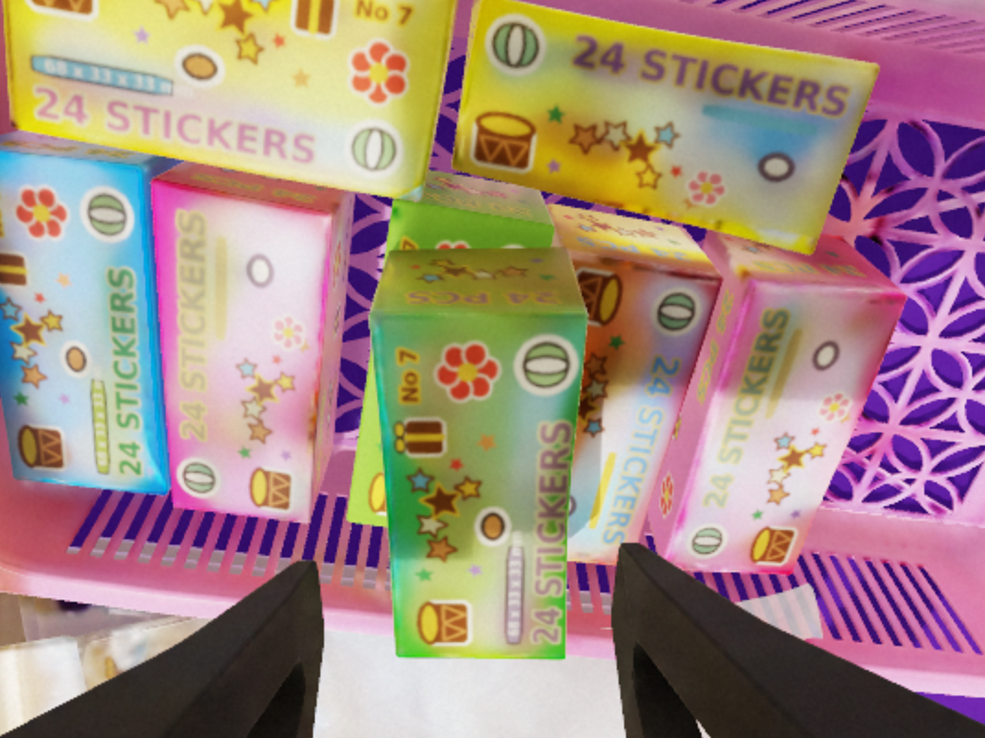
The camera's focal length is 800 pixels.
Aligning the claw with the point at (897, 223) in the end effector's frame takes 0.091 metres right and 0.033 metres up.
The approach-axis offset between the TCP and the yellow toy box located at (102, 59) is 0.048 metres.
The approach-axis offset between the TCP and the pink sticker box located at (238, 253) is 0.048 metres.
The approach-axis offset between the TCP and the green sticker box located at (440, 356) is 0.016 metres.
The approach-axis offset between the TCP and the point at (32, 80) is 0.048 metres.
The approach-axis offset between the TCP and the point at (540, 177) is 0.048 metres.
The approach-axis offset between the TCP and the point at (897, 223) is 0.081 metres.
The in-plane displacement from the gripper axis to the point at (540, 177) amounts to 0.012 metres right and 0.048 metres up.
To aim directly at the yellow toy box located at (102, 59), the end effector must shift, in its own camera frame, up.
